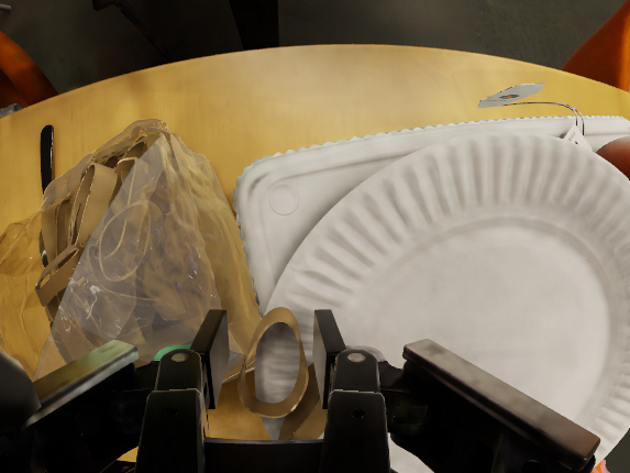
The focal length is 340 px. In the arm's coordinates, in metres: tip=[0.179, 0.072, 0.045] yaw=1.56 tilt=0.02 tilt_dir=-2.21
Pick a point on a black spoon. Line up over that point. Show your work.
Black spoon: pixel (47, 173)
Going straight down, the gripper lands at: (271, 323)
Gap right in the image ≈ -0.234 m
Gap up in the image ≈ 0.081 m
Image right, in the arm's axes = (cos(yaw), sin(yaw)) = (cos(1.56), sin(1.56)) = (0.011, 1.000)
Image up, in the arm's axes = (-sin(yaw), cos(yaw)) = (-1.000, 0.011)
Move = gap right * image right + gap up * image up = -0.234 * (0.011, 1.000) + 0.081 * (-1.000, 0.011) = (-0.084, -0.233) m
Target = tip + move = (0.179, 0.072) + (-0.084, -0.233) = (0.095, -0.161) m
Distance to move = sqrt((-0.084)^2 + (-0.233)^2) = 0.248 m
Lined up already (within 0.02 m)? 0.248 >= 0.02, so no
